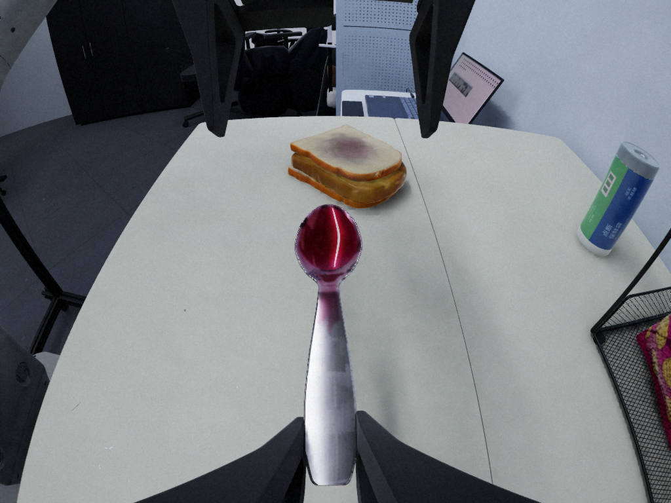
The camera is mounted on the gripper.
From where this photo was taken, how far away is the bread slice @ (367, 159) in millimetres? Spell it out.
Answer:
four hundred twenty-five millimetres
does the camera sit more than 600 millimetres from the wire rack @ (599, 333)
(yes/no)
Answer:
no
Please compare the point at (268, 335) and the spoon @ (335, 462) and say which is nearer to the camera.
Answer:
the spoon @ (335, 462)
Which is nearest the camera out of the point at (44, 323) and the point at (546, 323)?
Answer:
the point at (546, 323)
